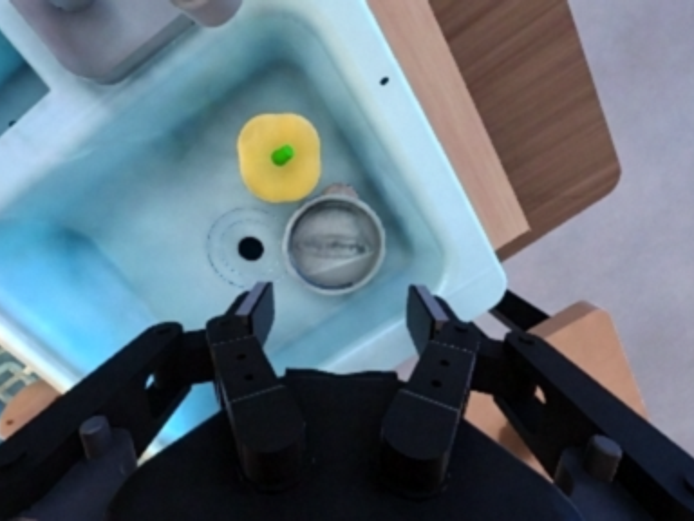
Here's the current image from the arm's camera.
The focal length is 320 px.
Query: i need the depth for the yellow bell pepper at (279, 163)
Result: ~14.8cm
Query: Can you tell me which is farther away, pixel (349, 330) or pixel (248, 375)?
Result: Pixel (349, 330)
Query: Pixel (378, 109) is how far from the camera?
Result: ~15.2cm
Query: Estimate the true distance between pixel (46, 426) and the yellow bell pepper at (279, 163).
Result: ~12.2cm
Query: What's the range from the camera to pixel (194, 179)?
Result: ~19.9cm
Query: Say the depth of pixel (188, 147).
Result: ~19.2cm
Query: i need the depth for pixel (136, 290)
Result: ~21.5cm
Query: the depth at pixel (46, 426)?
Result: ~6.3cm
